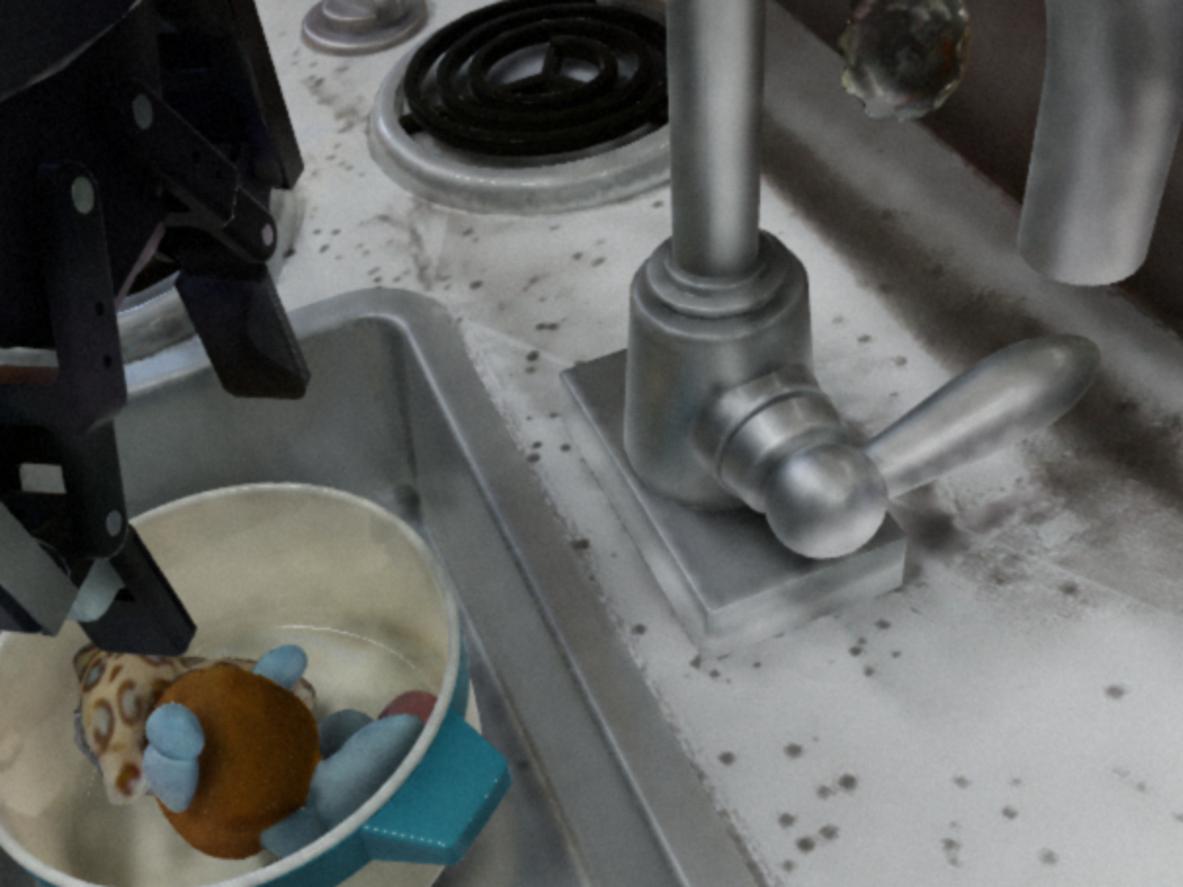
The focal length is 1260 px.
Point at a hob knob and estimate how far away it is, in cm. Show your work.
Position in the image: (349, 10)
Edge pixels: (325, 2), (407, 2)
Apparent size = 407 - 325 = 82 px
Actual size: about 3.5 cm
Depth = focal length * actual size / apparent size = 1260 * 3.5 / 82 = 53.8 cm
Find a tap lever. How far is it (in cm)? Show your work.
Position in the image: (782, 445)
Edge pixels: (758, 512), (1027, 339)
Apparent size = sqrt((1027 - 758)^2 + (512 - 339)^2) = 320 px
Actual size: about 6.7 cm
Depth = focal length * actual size / apparent size = 1260 * 6.7 / 320 = 26.4 cm
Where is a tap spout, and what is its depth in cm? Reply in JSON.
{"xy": [1109, 166], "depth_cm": 16.8}
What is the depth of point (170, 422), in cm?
38.7
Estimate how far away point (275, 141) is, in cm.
27.5
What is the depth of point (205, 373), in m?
0.38
